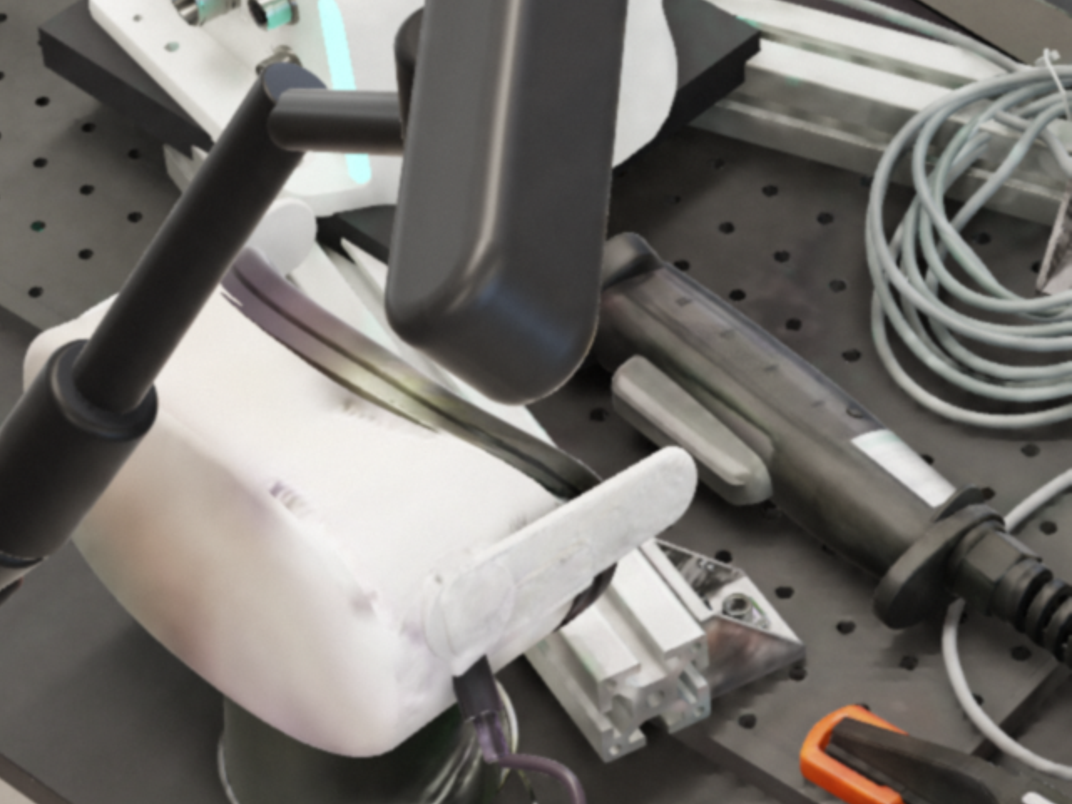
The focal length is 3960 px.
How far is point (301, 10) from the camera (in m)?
1.349
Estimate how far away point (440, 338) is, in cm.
72.5
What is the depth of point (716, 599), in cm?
127.9
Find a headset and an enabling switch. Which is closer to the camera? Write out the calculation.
Headset: at (373, 520), depth ≈ 112.8 cm
Enabling switch: at (843, 482), depth ≈ 126.9 cm
Depths: 112.8 < 126.9
Closer: headset
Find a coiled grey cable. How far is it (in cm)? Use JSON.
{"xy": [923, 218], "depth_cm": 137.3}
